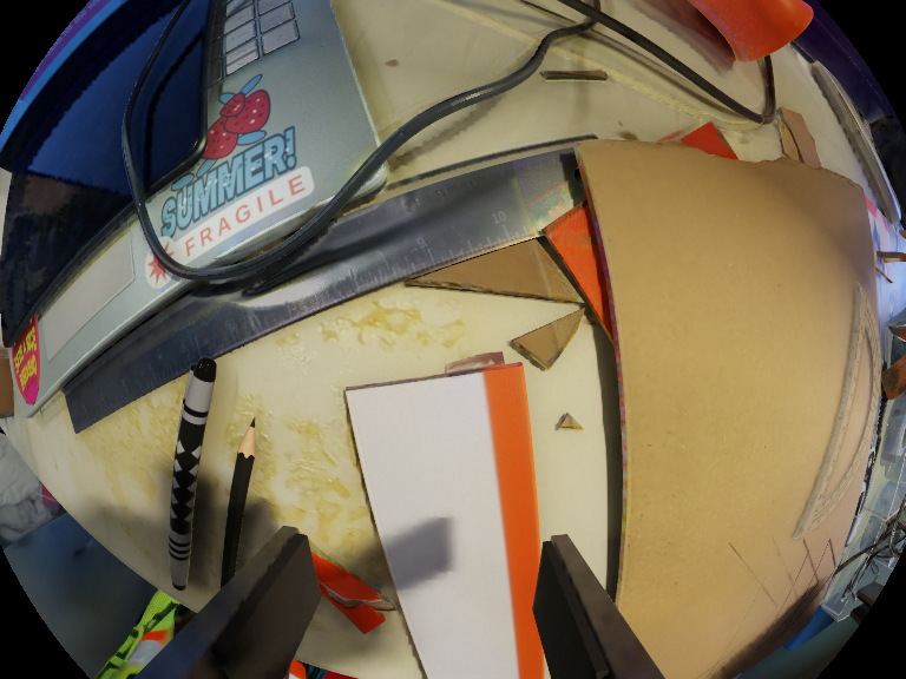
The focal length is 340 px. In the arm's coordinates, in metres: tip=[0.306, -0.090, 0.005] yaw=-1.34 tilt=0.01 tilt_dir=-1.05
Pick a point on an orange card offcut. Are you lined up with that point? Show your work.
Orange card offcut: pixel (576, 244)
Going straight down, the gripper lands at: (429, 503)
Offset right in the picture ~ 0.049 m
Offset up in the picture ~ 0.087 m
Picture right, in the arm's axes = (cos(yaw), sin(yaw)) = (cos(-1.34), sin(-1.34)) = (0.229, -0.973)
Picture up, in the arm's axes = (-sin(yaw), cos(yaw)) = (0.973, 0.229)
Move = offset right * picture right + offset up * picture up = 0.049 * (0.229, -0.973) + 0.087 * (0.973, 0.229) = (0.096, -0.028) m
Target = tip + move = (0.306, -0.090) + (0.096, -0.028) = (0.402, -0.118) m
Length of the move = sqrt(0.096**2 + (-0.028)**2) = 0.100 m
Lined up (within 0.02 m)? 0.100 >= 0.02, so no
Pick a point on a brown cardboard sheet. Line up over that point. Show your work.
Brown cardboard sheet: pixel (701, 409)
Going straight down, the gripper lands at: (429, 503)
Offset right in the picture ~ 0.101 m
Offset up in the picture ~ 0.030 m
Picture right, in the arm's axes = (cos(yaw), sin(yaw)) = (cos(-1.34), sin(-1.34)) = (0.229, -0.973)
Picture up, in the arm's axes = (-sin(yaw), cos(yaw)) = (0.973, 0.229)
Move = offset right * picture right + offset up * picture up = 0.101 * (0.229, -0.973) + 0.030 * (0.973, 0.229) = (0.052, -0.091) m
Target = tip + move = (0.306, -0.090) + (0.052, -0.091) = (0.358, -0.181) m
Length of the move = sqrt(0.052**2 + (-0.091)**2) = 0.105 m
Already lined up (within 0.02 m)? 0.105 >= 0.02, so no
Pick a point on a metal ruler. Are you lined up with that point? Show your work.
Metal ruler: pixel (205, 316)
Going straight down, the gripper lands at: (429, 503)
Offset right in the picture ~ -0.086 m
Offset up in the picture ~ 0.065 m
Picture right, in the arm's axes = (cos(yaw), sin(yaw)) = (cos(-1.34), sin(-1.34)) = (0.229, -0.973)
Picture up, in the arm's axes = (-sin(yaw), cos(yaw)) = (0.973, 0.229)
Move = offset right * picture right + offset up * picture up = -0.086 * (0.229, -0.973) + 0.065 * (0.973, 0.229) = (0.044, 0.099) m
Target = tip + move = (0.306, -0.090) + (0.044, 0.099) = (0.350, 0.009) m
Length of the move = sqrt(0.044**2 + 0.099**2) = 0.108 m
Lined up (within 0.02 m)? 0.108 >= 0.02, so no
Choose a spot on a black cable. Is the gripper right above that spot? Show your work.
Black cable: pixel (340, 202)
Going straight down, the gripper lands at: (429, 503)
Offset right in the picture ~ -0.025 m
Offset up in the picture ~ 0.096 m
Picture right, in the arm's axes = (cos(yaw), sin(yaw)) = (cos(-1.34), sin(-1.34)) = (0.229, -0.973)
Picture up, in the arm's axes = (-sin(yaw), cos(yaw)) = (0.973, 0.229)
Move = offset right * picture right + offset up * picture up = -0.025 * (0.229, -0.973) + 0.096 * (0.973, 0.229) = (0.088, 0.046) m
Target = tip + move = (0.306, -0.090) + (0.088, 0.046) = (0.394, -0.044) m
Length of the move = sqrt(0.088**2 + 0.046**2) = 0.099 m
Lined up (within 0.02 m)? 0.099 >= 0.02, so no
